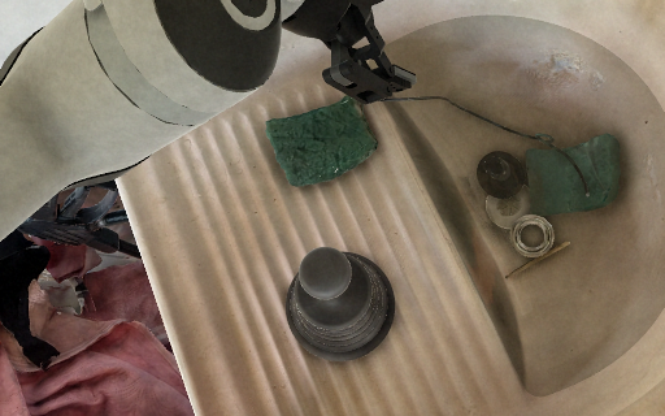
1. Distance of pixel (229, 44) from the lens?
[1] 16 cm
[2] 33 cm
[2] 33 cm
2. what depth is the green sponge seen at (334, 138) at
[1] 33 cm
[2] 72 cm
[2] 72 cm
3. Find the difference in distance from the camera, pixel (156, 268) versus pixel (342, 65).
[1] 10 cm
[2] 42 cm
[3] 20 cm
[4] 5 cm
[3] 20 cm
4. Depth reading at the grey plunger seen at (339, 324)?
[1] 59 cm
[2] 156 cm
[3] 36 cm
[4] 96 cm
[1] 59 cm
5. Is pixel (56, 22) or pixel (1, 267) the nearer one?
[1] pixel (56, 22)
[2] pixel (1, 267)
[1] pixel (56, 22)
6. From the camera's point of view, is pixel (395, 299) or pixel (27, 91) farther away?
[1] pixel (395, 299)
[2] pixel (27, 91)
[1] pixel (395, 299)
